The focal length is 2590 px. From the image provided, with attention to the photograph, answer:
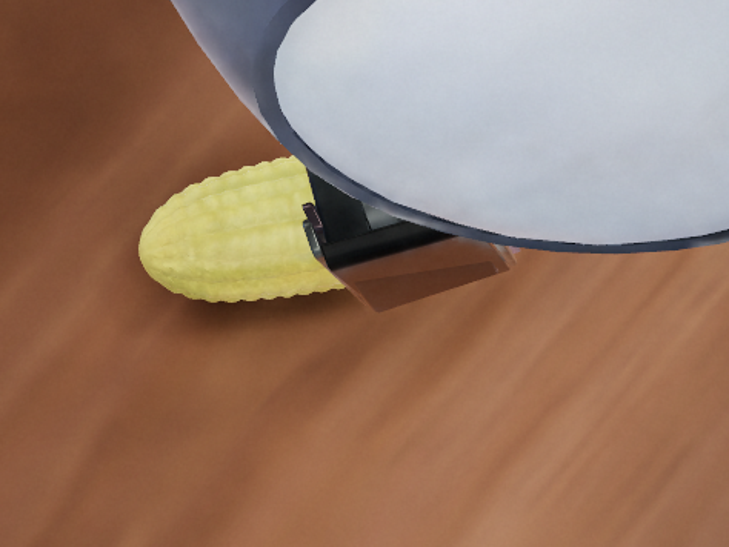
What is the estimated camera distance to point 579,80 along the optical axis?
24.5cm

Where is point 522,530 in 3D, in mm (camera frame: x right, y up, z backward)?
(36, -59, -596)

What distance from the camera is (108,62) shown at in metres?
0.646

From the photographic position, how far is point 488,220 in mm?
275

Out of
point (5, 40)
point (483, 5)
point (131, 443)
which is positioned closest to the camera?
point (483, 5)

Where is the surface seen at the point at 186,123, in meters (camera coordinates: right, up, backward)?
(-0.044, 0.037, -0.639)

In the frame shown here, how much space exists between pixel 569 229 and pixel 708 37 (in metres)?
0.040

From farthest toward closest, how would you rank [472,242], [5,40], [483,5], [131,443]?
[5,40], [131,443], [472,242], [483,5]

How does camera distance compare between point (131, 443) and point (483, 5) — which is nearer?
point (483, 5)

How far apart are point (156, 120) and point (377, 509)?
11.5 cm

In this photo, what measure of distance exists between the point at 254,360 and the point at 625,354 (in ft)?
0.290

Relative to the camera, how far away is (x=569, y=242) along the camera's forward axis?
28.2cm

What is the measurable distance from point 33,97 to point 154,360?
7.8 centimetres

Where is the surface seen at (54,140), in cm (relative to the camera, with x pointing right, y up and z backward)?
(-7.6, 3.3, -63.5)

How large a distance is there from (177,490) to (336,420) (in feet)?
0.134

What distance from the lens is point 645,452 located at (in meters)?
0.607

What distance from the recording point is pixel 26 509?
590mm

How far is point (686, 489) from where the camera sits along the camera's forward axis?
0.603 meters

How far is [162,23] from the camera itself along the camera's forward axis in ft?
2.139

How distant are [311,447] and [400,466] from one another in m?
0.021

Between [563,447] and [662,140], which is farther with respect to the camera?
[563,447]

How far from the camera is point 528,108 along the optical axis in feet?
0.818

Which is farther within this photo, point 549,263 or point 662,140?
point 549,263
